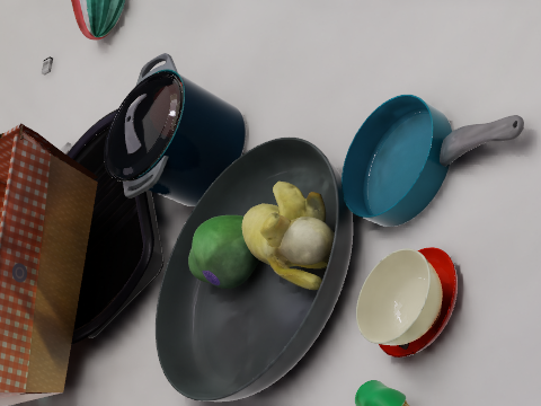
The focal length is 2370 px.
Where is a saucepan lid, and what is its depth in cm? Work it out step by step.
Pixel: (150, 106)
Edges: (116, 180), (170, 73)
Size in pixels = sqrt((170 - 116)**2 + (180 - 73)**2) = 120 px
Real size ~ 11.3 cm
Depth = focal length * real size / size in pixels = 2370 * 11.3 / 120 = 223.2 cm
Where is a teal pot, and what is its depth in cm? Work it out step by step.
Pixel: (205, 152)
Edges: (178, 202), (194, 83)
Size in pixels = sqrt((194 - 178)**2 + (202 - 83)**2) = 120 px
Real size ~ 11.6 cm
Depth = focal length * real size / size in pixels = 2370 * 11.6 / 120 = 229.1 cm
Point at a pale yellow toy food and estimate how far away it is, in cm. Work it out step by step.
Pixel: (296, 215)
Edges: (275, 271), (302, 194)
Size in pixels = sqrt((302 - 275)**2 + (271 - 194)**2) = 82 px
Real size ~ 7.2 cm
Depth = focal length * real size / size in pixels = 2370 * 7.2 / 82 = 208.1 cm
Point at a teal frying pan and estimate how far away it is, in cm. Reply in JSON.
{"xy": [378, 184], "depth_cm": 203.6}
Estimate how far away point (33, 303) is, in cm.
226.5
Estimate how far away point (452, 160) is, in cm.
194.5
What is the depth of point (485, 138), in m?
1.906
